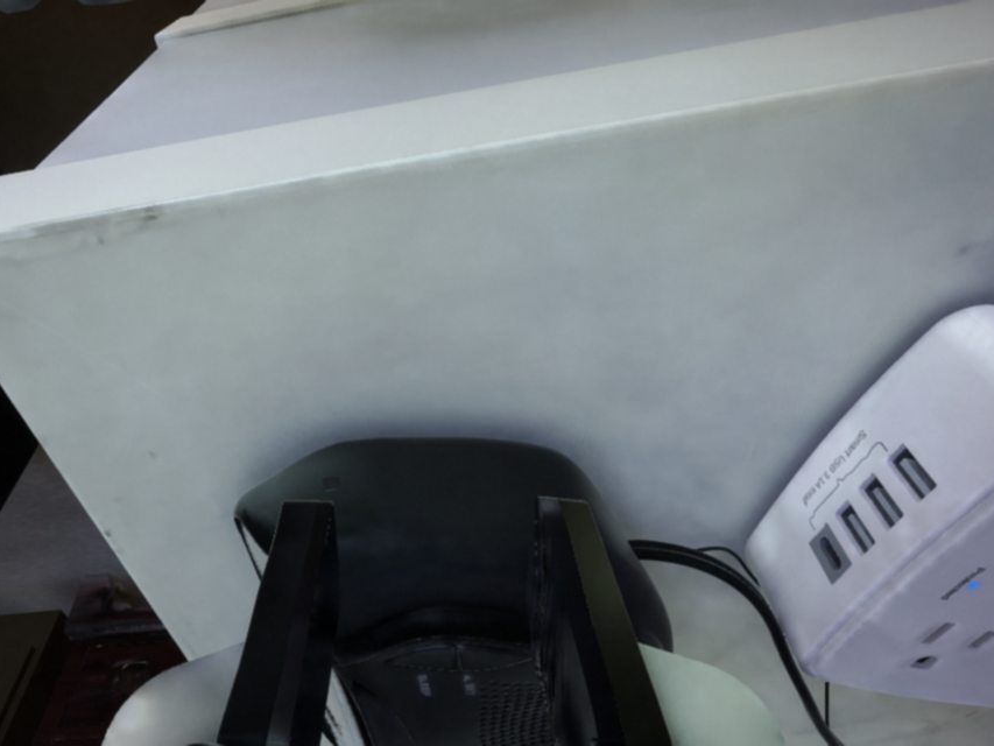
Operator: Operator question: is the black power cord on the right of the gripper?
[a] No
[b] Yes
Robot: [b] Yes
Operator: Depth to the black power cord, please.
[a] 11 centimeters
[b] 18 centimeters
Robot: [b] 18 centimeters
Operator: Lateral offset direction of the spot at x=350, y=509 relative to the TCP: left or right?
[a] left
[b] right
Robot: [a] left
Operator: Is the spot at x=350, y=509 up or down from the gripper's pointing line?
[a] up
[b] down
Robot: [b] down
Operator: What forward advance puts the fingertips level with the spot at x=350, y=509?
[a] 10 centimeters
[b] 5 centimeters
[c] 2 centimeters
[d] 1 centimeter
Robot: [b] 5 centimeters
